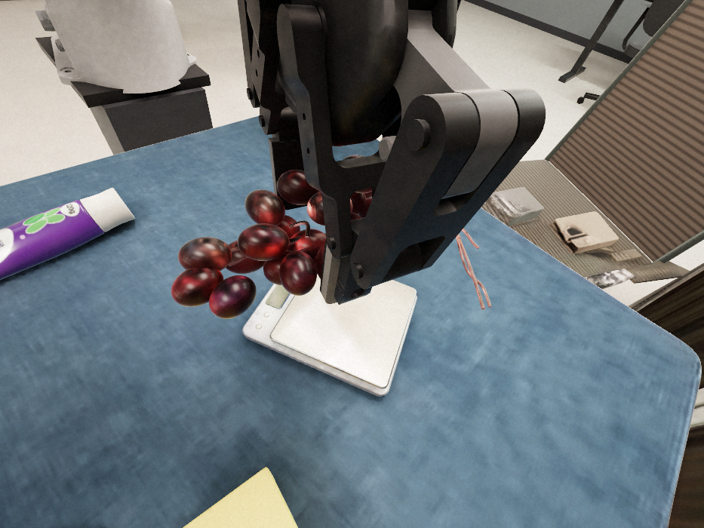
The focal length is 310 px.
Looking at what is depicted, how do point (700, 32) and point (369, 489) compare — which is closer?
point (369, 489)

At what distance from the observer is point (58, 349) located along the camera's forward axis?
22.9 centimetres

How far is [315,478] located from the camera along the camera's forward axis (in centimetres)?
20.1

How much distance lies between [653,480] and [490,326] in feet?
0.503

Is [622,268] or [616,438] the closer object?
[616,438]

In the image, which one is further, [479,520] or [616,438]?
[616,438]

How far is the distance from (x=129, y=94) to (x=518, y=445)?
610 mm

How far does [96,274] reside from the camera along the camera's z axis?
0.270 m

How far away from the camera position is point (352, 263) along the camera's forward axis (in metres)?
0.098

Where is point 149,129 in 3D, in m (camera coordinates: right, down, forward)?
(-0.305, -0.203, 0.481)

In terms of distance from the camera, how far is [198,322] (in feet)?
0.841

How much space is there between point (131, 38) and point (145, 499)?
50.9cm

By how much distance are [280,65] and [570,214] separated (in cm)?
102.9

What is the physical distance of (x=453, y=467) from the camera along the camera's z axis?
0.216 metres

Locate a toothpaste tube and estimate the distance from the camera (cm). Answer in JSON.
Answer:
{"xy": [55, 226], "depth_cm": 26.2}

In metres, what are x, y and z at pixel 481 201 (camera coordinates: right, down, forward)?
(0.031, -0.015, 0.074)

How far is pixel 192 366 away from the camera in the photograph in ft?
0.768

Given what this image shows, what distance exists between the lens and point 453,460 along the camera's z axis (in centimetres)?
21.9
